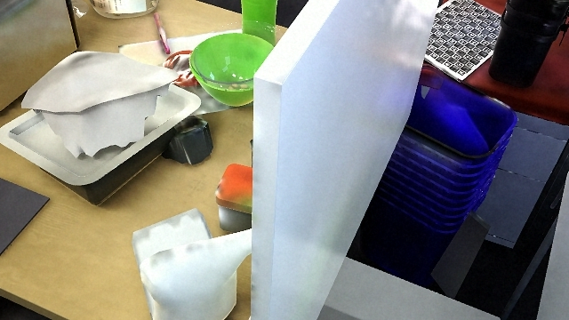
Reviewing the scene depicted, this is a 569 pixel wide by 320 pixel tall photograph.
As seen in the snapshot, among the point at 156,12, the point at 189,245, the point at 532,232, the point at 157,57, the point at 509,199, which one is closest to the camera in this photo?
the point at 189,245

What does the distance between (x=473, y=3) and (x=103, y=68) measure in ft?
3.55

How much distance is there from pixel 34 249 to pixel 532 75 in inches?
44.18

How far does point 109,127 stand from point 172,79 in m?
0.12

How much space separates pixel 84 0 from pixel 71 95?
46.6 centimetres

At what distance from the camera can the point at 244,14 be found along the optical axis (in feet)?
3.94

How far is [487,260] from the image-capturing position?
1.90 m

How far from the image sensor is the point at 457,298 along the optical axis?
1.81m

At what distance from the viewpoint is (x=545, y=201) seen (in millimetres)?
1816

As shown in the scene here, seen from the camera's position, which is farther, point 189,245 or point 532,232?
point 532,232

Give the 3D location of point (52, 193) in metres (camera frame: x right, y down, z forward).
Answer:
(-0.365, 0.053, 1.051)

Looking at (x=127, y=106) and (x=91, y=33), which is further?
(x=91, y=33)

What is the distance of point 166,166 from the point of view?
1.10 metres

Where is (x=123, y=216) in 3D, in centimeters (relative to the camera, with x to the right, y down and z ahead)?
(-24.8, 8.7, 102.7)

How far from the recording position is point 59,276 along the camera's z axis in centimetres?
95.0

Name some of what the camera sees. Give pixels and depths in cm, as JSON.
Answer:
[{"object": "black bin", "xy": [522, 68], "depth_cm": 150.6}, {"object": "green bowl", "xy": [235, 95], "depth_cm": 112.2}, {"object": "white container", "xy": [182, 257], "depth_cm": 80.7}]

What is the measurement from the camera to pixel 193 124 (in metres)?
1.13

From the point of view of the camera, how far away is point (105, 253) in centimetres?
98.0
